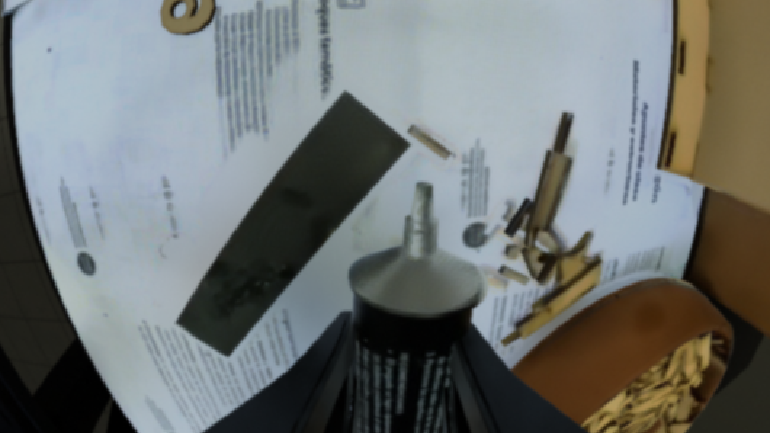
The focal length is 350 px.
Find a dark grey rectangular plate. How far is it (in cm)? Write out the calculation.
Location: (284, 227)
Opposite edges: (255, 202), (315, 253)
Size in the image = √((315 − 255)² + (253 − 202)²) = 79 px
Physical size ≈ 2.3 cm
Distance = focal length × physical size / size in the image = 350 × 2.3 / 79 = 10.2 cm
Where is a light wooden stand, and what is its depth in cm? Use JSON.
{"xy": [727, 64], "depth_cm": 9.9}
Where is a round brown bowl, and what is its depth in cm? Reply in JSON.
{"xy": [635, 310], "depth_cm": 11.0}
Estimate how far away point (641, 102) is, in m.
0.110
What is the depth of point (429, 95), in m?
0.096
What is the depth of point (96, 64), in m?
0.073
